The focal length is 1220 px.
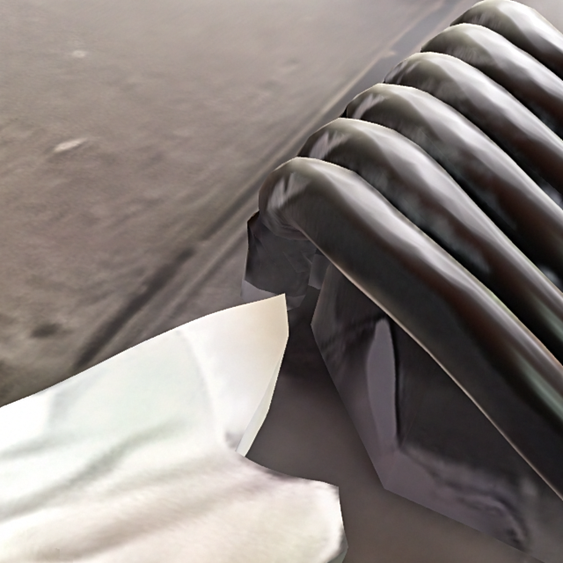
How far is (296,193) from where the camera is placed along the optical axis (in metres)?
0.32

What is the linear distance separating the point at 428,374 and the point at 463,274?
0.04 meters

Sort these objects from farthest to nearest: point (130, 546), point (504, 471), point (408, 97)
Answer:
point (408, 97) → point (504, 471) → point (130, 546)

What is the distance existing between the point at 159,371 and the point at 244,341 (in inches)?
0.96

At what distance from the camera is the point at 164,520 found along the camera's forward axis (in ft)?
0.98

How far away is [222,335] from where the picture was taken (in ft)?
1.07

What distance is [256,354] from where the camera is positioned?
0.33 m

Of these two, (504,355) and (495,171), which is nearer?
(504,355)

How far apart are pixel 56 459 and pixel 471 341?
0.362 ft

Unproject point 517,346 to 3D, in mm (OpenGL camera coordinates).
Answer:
(52, -14, -268)

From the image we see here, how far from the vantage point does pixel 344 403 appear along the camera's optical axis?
14.02 inches

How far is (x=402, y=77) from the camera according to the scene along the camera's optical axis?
15.55 inches

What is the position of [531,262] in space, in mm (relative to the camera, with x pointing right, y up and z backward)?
(62, 5, -300)

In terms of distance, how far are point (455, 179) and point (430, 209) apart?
0.02 meters

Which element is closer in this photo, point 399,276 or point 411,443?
point 399,276

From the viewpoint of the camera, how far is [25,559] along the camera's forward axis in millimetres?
282

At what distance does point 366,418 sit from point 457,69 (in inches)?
4.36

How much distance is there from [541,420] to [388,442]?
73mm

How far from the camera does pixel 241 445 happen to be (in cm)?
32.5

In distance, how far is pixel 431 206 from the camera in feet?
1.00

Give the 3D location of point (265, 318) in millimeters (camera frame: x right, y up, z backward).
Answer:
(-4, -10, -335)

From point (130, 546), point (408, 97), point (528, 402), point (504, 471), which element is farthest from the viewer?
point (408, 97)

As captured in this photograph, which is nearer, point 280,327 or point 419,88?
point 280,327
